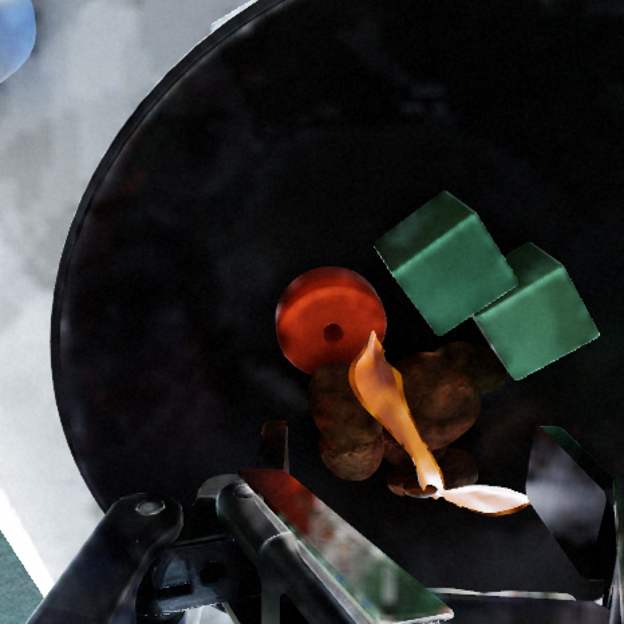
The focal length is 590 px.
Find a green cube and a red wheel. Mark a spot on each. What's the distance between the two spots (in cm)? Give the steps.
Green cube: at (541, 332), depth ≈ 16.1 cm
Red wheel: at (314, 324), depth ≈ 17.1 cm
Gap in the image plane ≈ 6.2 cm
Depth gap = 17.1 − 16.1 = 1.0 cm
Distance = √(gap in the image plane² + depth gap²) = √(6.2² + 1.0²) = 6.3 cm
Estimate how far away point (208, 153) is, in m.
0.148
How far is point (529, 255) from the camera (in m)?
0.168
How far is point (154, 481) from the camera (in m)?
0.165
